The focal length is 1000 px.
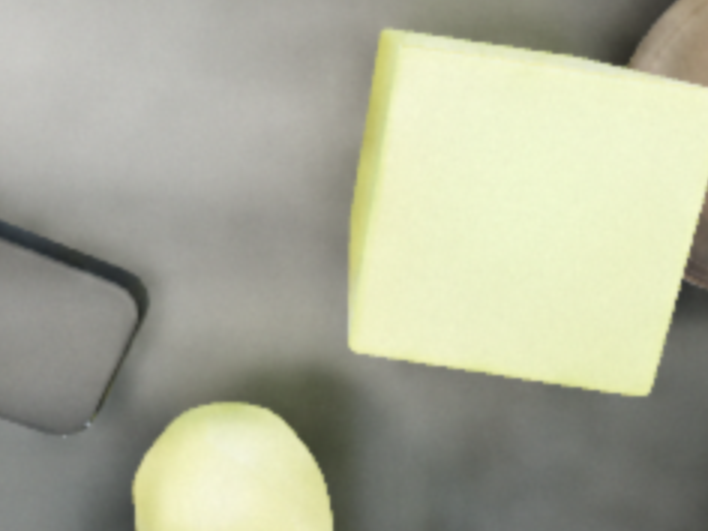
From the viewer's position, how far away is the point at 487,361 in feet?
0.32

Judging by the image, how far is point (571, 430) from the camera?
164 mm

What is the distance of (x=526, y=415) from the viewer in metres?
0.16

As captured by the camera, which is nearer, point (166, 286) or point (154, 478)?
point (154, 478)

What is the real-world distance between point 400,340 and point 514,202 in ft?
0.06

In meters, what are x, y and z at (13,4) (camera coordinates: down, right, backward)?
(-0.039, -0.051, -0.148)

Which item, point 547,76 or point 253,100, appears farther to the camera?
point 253,100

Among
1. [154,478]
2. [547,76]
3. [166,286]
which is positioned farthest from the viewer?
[166,286]

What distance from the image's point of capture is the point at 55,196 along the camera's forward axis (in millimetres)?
155

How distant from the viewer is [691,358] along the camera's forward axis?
161mm

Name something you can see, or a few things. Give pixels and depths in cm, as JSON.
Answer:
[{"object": "yellow block", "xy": [496, 205], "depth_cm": 9.3}]

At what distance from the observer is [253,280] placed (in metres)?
0.16

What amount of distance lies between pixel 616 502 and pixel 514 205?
91 mm

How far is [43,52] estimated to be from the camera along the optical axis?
0.491ft

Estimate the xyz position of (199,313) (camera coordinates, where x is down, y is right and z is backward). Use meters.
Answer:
(0.008, -0.025, -0.159)

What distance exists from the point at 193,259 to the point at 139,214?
0.036 feet

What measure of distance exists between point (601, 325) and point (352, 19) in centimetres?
7.1

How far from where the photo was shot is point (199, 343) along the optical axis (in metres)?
0.16
